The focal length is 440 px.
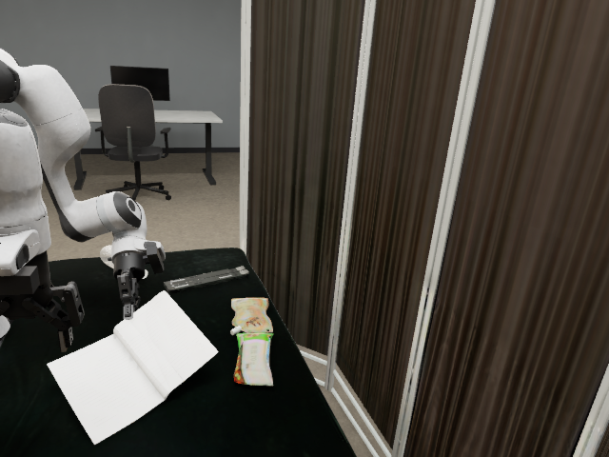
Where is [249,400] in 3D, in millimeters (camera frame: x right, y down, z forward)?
(-122, 382, 974)

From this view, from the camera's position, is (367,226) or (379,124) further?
(367,226)

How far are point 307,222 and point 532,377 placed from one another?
41.38 inches

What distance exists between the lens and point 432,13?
1.201 m

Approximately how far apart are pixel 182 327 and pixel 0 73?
640 millimetres

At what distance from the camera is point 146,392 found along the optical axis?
948 mm

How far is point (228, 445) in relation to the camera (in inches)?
33.85

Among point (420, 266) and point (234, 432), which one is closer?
point (234, 432)

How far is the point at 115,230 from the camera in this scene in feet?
3.707

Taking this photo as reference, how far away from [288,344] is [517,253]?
24.02 inches

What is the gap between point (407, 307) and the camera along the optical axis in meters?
1.429

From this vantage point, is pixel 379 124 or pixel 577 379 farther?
pixel 379 124

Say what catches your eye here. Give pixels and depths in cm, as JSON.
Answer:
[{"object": "folded white paper", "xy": [136, 368], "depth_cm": 98.5}, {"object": "folded laptop stand", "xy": [205, 277], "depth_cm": 145.6}, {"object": "beige spout pouch", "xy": [249, 318], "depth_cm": 123.2}]

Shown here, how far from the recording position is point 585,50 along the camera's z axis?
829 millimetres

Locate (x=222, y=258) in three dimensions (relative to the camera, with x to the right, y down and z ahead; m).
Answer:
(-0.306, 0.111, 1.628)

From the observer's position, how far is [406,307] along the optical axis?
143.6cm

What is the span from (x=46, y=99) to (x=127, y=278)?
42.9cm

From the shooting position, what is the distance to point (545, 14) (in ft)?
2.935
